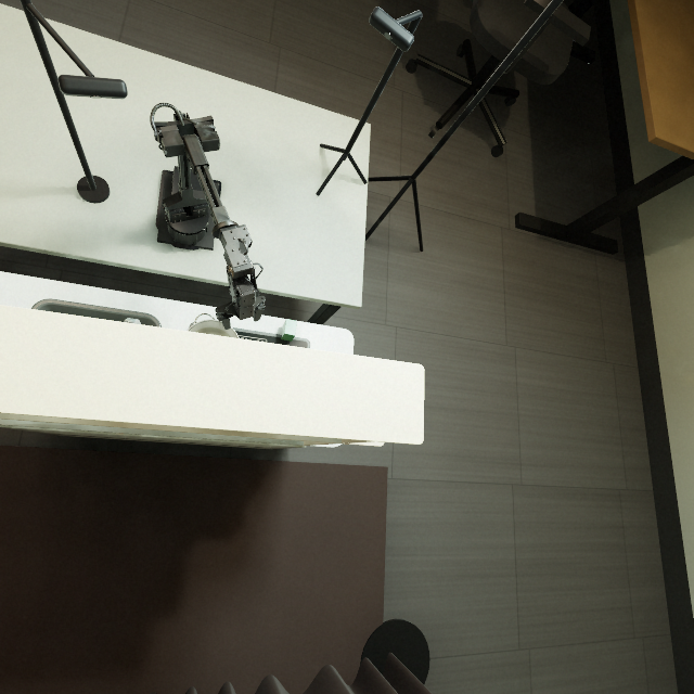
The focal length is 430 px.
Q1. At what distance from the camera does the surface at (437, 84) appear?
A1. 2.17 m.

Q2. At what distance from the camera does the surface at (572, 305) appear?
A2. 2.14 m.

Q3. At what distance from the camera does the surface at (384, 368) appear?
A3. 0.64 m.

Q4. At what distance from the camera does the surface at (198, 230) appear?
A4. 1.04 m.

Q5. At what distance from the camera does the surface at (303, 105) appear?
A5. 1.33 m.

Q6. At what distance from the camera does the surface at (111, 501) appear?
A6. 1.29 m.

